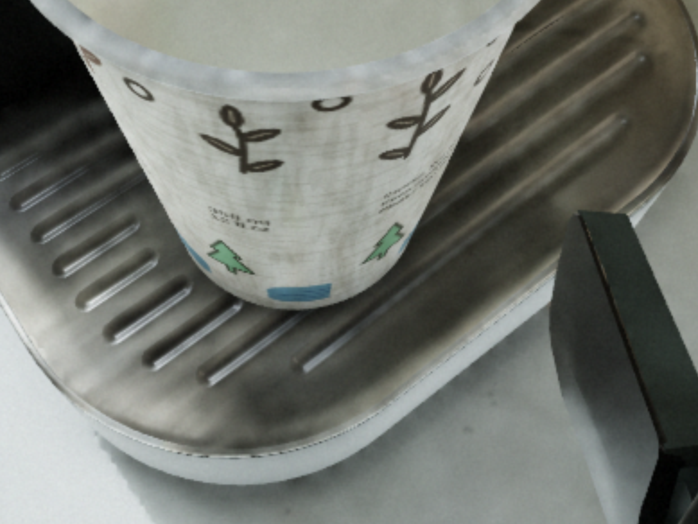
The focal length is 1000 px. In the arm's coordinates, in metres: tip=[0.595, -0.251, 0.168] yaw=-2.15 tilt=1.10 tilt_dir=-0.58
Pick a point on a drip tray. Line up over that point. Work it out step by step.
Drip tray: pixel (392, 413)
Going straight down, the gripper lands at: (260, 385)
Error right in the picture ≈ 0.030 m
Error up in the picture ≈ -0.002 m
Picture right, in the arm's axes = (cos(yaw), sin(yaw)) = (cos(-2.15), sin(-2.15)) = (-0.547, -0.837)
Picture up, in the arm's axes = (-sin(yaw), cos(yaw)) = (0.837, -0.547)
Move = error right × picture right + error up × picture up = 0.030 × (-0.547, -0.837) + (-0.002) × (0.837, -0.547) = (-0.018, -0.024) m
Goal = tip + move = (0.595, -0.251) + (-0.018, -0.024) = (0.577, -0.275) m
Length of the move = √((-0.018)² + (-0.024)²) = 0.030 m
Lined up already (within 0.02 m)? 0.030 ≥ 0.02, so no
